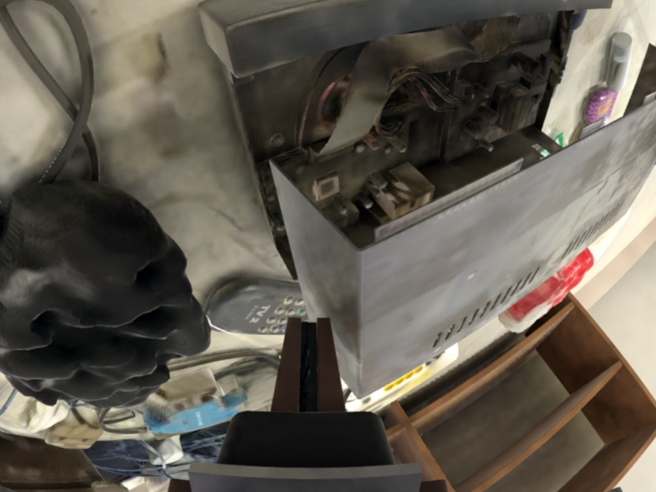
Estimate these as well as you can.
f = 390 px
(1) Roughly how much farther back than the spot at (45, 237) is the spot at (134, 400) (m)?
Solution: 0.081
(2) Roughly how much farther back than the grey metal casing cover at (505, 253) is the spot at (182, 425) (m)?
Solution: 0.173
(3) Roughly how much farther back than the spot at (530, 192) is the spot at (597, 93) (m)?
Solution: 0.195
(4) Roughly how much farther back than the dark grey cord at (56, 1) is the spot at (334, 143) (m)?
Solution: 0.088
(5) Distance of the spot at (106, 443) from the lens (m)?
Solution: 0.406
